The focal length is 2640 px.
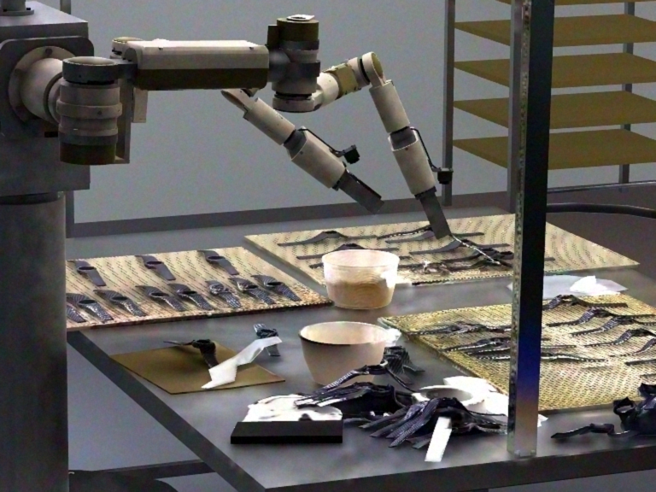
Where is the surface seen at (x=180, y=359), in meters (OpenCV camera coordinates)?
(-0.244, 0.188, 4.372)

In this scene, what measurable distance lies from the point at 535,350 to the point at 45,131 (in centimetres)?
81.5

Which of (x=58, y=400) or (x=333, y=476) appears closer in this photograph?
(x=333, y=476)

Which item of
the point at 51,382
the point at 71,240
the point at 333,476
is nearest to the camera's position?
the point at 333,476

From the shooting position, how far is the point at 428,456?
3.831 metres

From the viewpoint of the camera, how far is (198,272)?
4.984m

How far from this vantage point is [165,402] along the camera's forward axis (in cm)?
413.4

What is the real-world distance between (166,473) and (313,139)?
116.8 centimetres

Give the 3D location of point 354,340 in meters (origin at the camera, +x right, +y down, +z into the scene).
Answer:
(0.043, 0.154, 4.319)

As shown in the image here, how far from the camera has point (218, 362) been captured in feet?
14.283

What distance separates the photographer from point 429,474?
3.807 m

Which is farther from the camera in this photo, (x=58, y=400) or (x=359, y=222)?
(x=359, y=222)

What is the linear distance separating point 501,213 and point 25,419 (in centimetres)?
153.0

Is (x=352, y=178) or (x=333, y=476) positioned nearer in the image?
(x=333, y=476)

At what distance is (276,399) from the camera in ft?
13.467

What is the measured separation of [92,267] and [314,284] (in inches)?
16.56

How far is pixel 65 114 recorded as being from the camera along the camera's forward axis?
389.1cm

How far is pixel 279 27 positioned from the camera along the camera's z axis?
4.047 m

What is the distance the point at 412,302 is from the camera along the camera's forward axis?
4.773m

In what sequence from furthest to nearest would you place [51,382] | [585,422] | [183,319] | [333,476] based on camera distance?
1. [183,319]
2. [51,382]
3. [585,422]
4. [333,476]

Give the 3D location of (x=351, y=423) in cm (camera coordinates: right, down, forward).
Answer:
(3.6, 27.1, 403.2)

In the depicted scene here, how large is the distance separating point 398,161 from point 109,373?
59.7cm

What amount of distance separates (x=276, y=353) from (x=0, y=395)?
466mm
